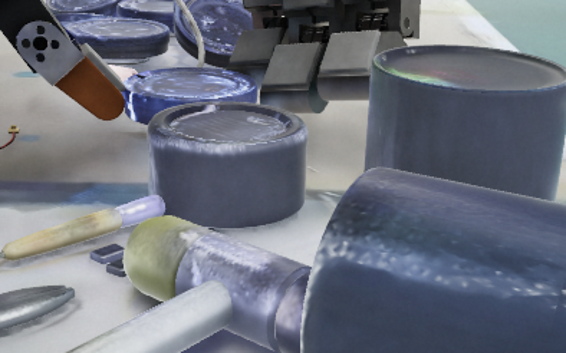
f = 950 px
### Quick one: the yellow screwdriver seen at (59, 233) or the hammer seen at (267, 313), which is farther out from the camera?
yellow screwdriver

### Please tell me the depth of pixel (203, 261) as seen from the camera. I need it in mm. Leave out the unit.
283

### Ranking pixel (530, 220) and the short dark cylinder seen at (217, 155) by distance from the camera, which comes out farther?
short dark cylinder seen at (217, 155)

